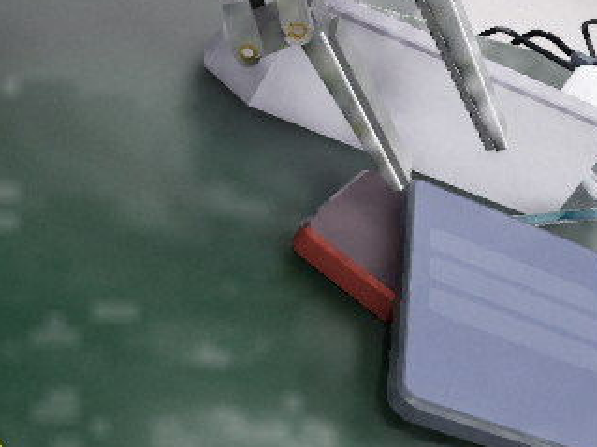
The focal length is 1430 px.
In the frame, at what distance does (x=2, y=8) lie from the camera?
582mm

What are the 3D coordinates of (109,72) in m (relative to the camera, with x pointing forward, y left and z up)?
(0.586, 0.077, 0.062)

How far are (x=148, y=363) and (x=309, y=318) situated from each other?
3.38 inches

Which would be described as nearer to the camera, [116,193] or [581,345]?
[116,193]

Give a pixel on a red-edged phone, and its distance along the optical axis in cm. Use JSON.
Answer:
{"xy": [349, 238], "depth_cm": 54.9}

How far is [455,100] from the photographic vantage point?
25.18 inches

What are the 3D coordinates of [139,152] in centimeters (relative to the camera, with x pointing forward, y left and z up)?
(54.7, 6.1, 2.7)

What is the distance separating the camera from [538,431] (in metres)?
0.490

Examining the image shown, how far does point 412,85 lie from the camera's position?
0.631 m

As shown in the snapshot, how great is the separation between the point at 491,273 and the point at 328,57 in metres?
0.121

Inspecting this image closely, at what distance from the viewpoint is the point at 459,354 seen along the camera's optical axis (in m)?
0.503

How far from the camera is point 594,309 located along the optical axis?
0.587 m

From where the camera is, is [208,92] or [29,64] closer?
[29,64]

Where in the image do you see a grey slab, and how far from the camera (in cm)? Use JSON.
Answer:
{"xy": [553, 96], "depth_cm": 64.7}

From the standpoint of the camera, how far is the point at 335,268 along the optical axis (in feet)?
1.765

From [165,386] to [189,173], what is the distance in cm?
13.1

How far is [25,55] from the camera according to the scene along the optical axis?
56.1 centimetres

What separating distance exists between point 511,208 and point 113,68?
0.679ft

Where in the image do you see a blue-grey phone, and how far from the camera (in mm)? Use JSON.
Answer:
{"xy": [517, 376], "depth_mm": 512}
